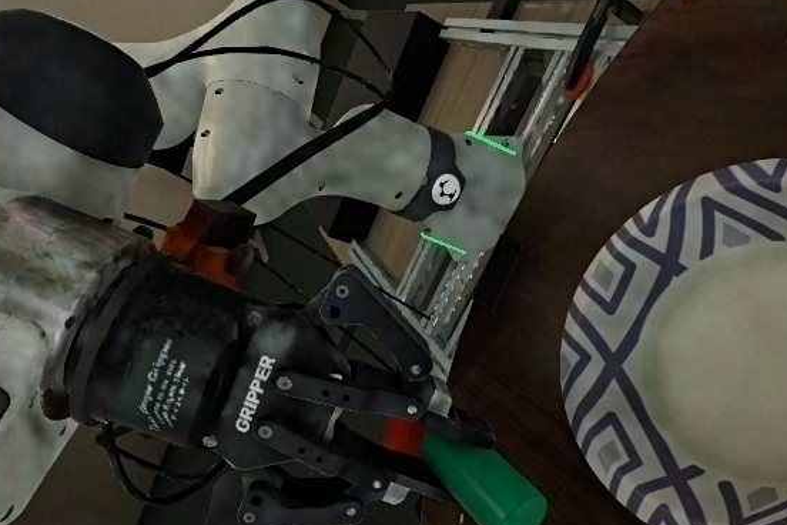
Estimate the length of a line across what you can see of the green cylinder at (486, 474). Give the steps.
Real size ~ 2.8 cm
Edges: (459, 502), (503, 458)
Size in the image = sqrt((503 - 459)**2 + (502 - 458)**2) = 62 px
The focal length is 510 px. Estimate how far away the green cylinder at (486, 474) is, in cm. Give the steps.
Depth = focal length * real size / size in the image = 510 * 2.8 / 62 = 23.0 cm
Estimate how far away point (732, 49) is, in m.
0.26
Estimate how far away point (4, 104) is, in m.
0.25
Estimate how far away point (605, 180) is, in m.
0.31
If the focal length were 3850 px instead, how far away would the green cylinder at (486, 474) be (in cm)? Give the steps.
Depth = focal length * real size / size in the image = 3850 * 2.8 / 62 = 173.9 cm
